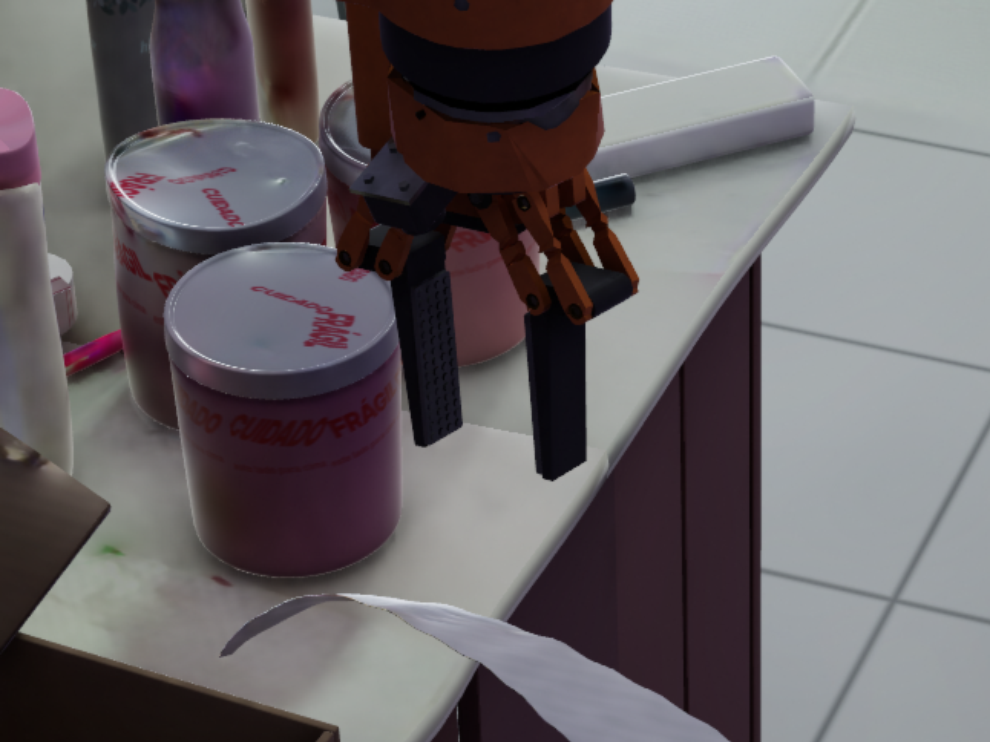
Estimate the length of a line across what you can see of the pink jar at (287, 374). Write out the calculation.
Physical size ≈ 14.4 cm
Edges: (267, 242), (318, 574)
Size in the image = sqrt((318 - 267)^2 + (574 - 242)^2) = 336 px
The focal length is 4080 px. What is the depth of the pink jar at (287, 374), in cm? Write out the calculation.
Distance from the camera = focal length * physical size / size in the image = 4080 * 14.4 / 336 = 174.9 cm
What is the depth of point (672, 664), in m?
2.083
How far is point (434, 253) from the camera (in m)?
1.487
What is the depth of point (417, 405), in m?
1.498
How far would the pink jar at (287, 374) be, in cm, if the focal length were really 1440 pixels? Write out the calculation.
Distance from the camera = focal length * physical size / size in the image = 1440 * 14.4 / 336 = 61.7 cm
